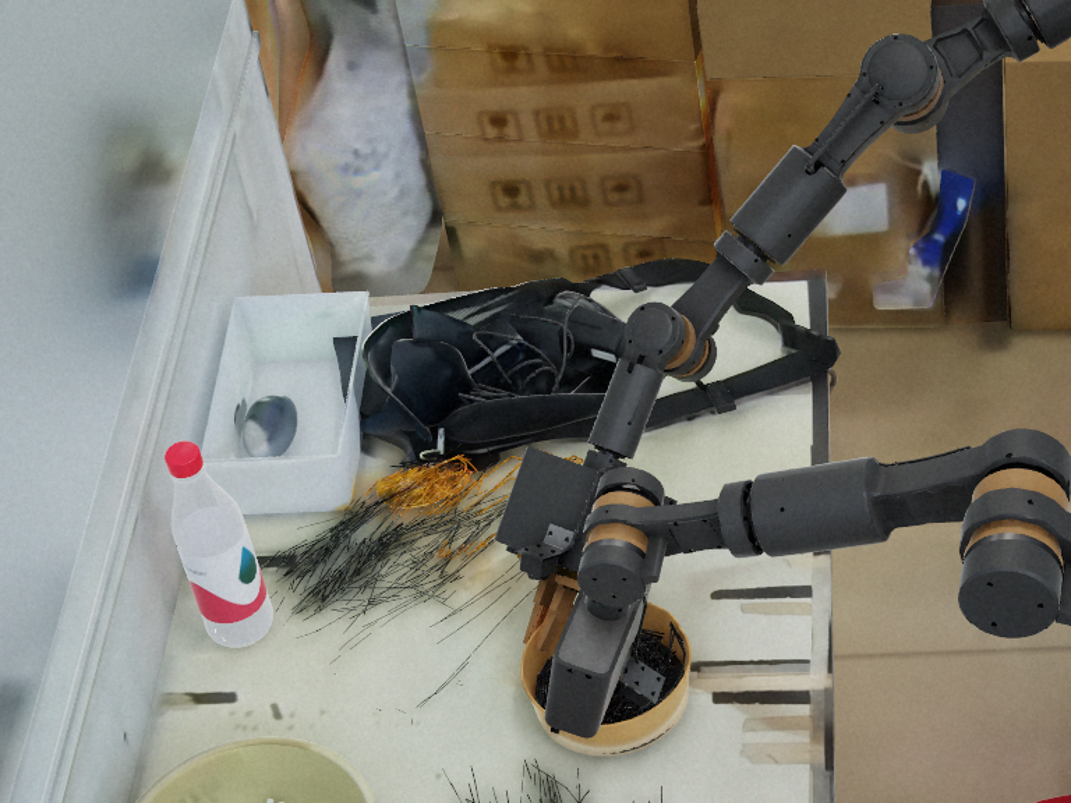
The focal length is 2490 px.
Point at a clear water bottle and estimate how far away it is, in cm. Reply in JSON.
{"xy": [243, 615], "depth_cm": 219.9}
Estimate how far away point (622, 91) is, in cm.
334.9
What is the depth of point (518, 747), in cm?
210.2
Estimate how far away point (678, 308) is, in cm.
218.0
